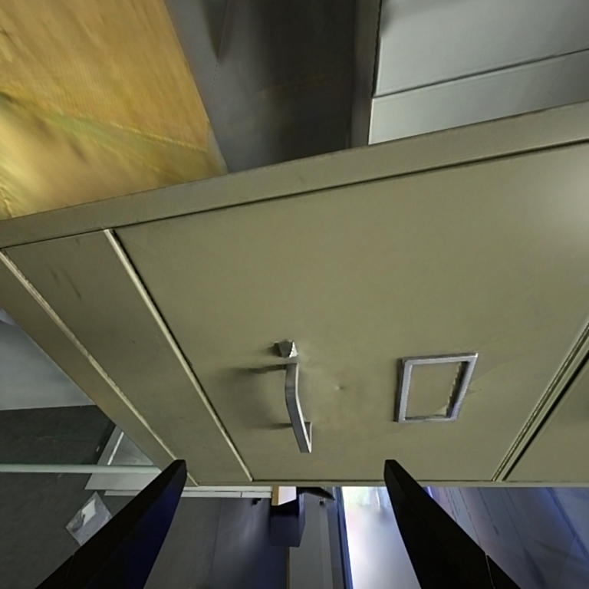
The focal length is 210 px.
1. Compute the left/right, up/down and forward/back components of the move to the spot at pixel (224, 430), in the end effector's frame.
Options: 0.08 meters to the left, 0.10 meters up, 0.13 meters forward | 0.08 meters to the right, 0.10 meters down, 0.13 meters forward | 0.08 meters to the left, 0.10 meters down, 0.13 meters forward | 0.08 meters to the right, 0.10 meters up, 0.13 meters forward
0.08 meters to the left, 0.10 meters down, 0.13 meters forward
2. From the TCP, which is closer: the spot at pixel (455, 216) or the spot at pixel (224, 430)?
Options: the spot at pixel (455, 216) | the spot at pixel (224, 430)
the spot at pixel (455, 216)
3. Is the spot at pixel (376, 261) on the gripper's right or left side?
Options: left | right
right
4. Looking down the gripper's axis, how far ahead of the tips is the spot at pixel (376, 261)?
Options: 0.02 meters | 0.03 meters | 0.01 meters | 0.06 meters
0.06 meters
